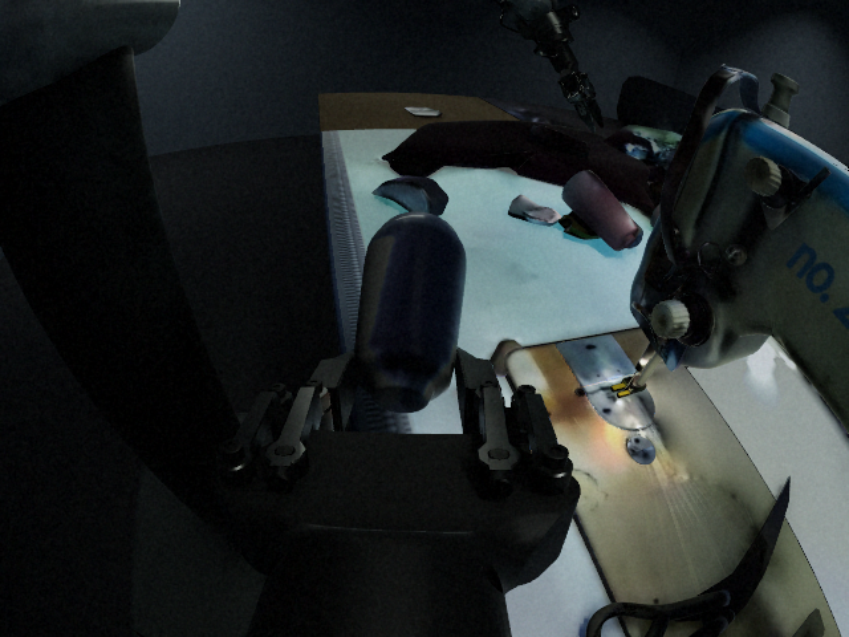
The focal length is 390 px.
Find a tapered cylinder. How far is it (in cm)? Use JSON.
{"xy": [418, 250], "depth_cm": 19.6}
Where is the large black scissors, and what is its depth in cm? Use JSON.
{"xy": [715, 619], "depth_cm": 14.2}
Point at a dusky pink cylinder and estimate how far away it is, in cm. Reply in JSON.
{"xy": [584, 201], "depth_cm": 45.9}
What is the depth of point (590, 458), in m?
0.244
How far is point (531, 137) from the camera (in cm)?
71.7
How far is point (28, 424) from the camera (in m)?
0.861
